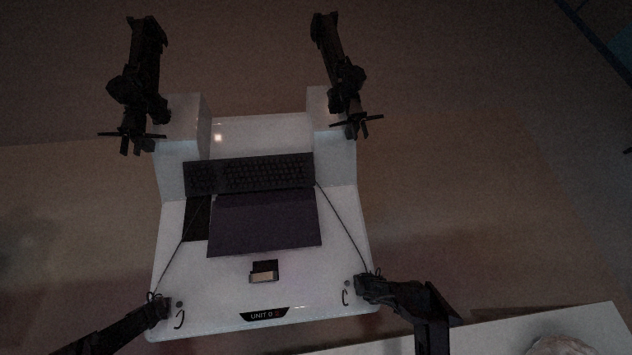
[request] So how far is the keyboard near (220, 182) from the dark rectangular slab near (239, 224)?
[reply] 0.156 m
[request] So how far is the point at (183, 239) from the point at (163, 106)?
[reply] 0.431 m
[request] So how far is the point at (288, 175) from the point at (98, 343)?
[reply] 0.621 m
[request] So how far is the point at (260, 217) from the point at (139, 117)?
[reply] 0.454 m
